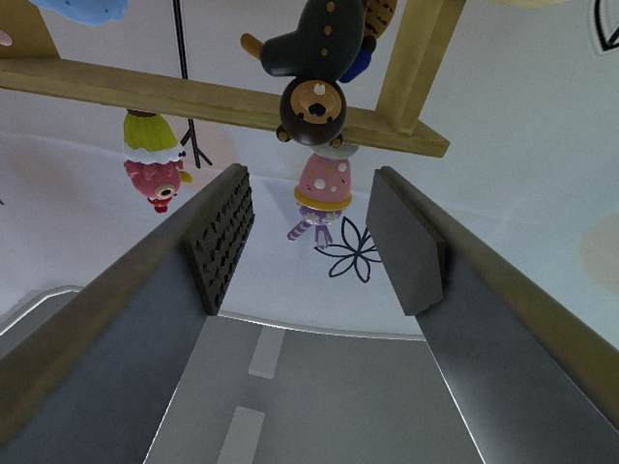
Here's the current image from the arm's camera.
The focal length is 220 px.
How far is the purple pink figurine at (332, 167) from the end effector fingertips?
A. 7.2 inches B. 2.6 inches C. 4.3 inches D. 1.6 inches
-> B. 2.6 inches
How far do the fingertips need to slide left or right to match up with the spot at pixel (49, 61)?
A. 6.5 inches to the right B. 6.5 inches to the left
-> B. 6.5 inches to the left
How far ahead, along the approach direction, is the spot at pixel (49, 61) from the gripper fingers?
A. 6.6 inches B. 3.7 inches
-> B. 3.7 inches
Tell me the sideways offset of the spot at pixel (342, 172) relative to the end effector.
A. 0.9 inches to the right B. 0.9 inches to the left
-> A. 0.9 inches to the right
Which way is the spot at pixel (252, 115) from the gripper, left or right?
A. left B. right
-> A. left
Given the gripper's current pointing direction, how far ahead of the fingertips is the spot at pixel (342, 172)?
A. 0.3 inches B. 0.7 inches C. 2.6 inches D. 1.3 inches
-> C. 2.6 inches
